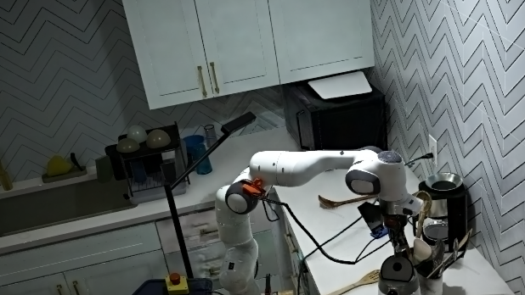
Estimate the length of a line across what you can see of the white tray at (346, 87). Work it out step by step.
True size ≈ 25.8 cm
Edges: (317, 93), (368, 82)
Size in the image = √((368 − 317)² + (93 − 82)²) = 52 px
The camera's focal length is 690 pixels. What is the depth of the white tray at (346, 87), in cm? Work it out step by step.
Depth = focal length × true size / size in the image = 690 × 25.8 / 52 = 342.3 cm
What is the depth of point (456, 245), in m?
2.25
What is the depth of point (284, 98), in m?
3.59
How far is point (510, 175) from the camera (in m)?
2.24
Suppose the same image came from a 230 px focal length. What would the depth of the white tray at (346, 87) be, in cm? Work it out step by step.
Depth = focal length × true size / size in the image = 230 × 25.8 / 52 = 114.1 cm
